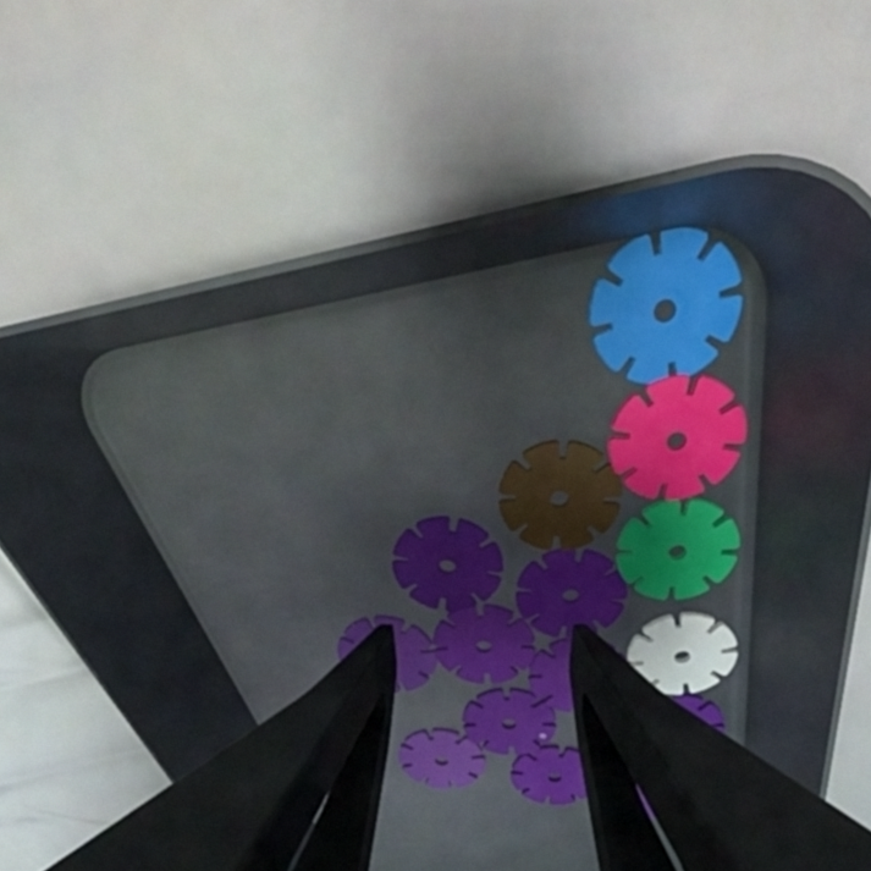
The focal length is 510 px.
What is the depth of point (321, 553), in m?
0.150
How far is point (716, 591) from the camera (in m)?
0.147
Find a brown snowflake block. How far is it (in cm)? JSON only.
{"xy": [583, 510], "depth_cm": 13.6}
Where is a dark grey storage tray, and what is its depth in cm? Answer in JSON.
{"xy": [198, 479], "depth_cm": 14.1}
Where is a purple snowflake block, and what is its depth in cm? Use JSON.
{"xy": [563, 569], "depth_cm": 14.5}
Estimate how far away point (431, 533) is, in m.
0.142
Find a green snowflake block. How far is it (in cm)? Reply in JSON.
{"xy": [667, 534], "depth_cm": 13.7}
